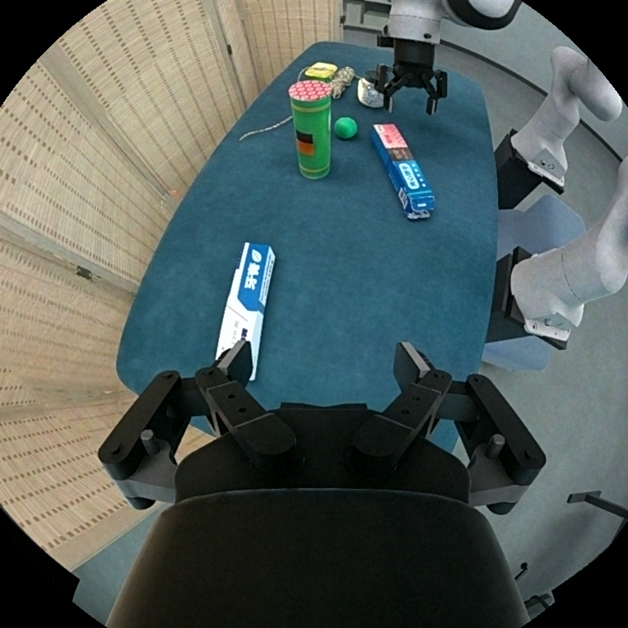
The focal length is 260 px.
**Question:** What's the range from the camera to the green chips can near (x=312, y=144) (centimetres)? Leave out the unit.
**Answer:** 39.4

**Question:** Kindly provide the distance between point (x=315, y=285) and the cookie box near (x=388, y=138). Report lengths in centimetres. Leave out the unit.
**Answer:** 36.7

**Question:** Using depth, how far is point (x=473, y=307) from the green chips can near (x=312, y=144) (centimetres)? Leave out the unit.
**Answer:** 42.6

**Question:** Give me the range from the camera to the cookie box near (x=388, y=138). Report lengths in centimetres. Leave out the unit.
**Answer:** 45.7

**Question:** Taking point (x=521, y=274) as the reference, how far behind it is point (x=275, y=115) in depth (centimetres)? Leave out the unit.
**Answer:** 14.7

